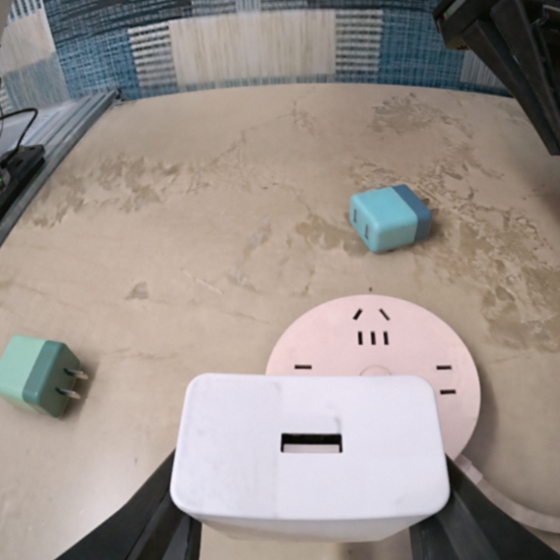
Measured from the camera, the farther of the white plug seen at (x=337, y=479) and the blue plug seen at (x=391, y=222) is the blue plug.
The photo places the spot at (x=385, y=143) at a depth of 36.2 centimetres.
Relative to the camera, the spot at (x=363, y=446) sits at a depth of 6.9 centimetres.
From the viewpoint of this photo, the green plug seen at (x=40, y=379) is 18.1 centimetres away.
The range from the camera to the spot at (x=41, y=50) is 50.5 centimetres.
